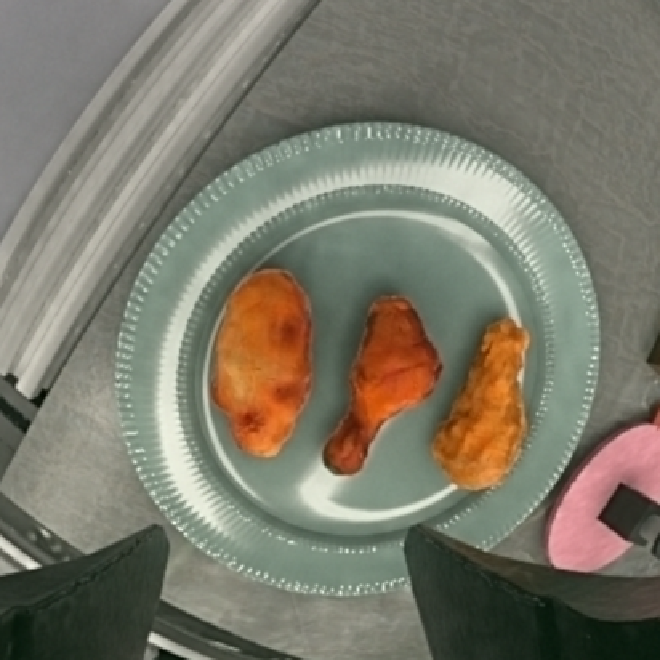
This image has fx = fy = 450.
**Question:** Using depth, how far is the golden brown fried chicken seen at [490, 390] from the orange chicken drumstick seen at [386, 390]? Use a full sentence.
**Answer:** The distance separating the golden brown fried chicken seen at [490, 390] and the orange chicken drumstick seen at [386, 390] is roughly 50 mm.

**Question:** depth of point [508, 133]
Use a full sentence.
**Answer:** The depth at point [508, 133] is 191 mm.

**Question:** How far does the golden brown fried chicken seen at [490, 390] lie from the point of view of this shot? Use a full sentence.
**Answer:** From the viewpoint of this photo, the golden brown fried chicken seen at [490, 390] is 183 mm away.

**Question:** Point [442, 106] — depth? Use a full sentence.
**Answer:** Point [442, 106] lies at roughly 184 mm from the camera.

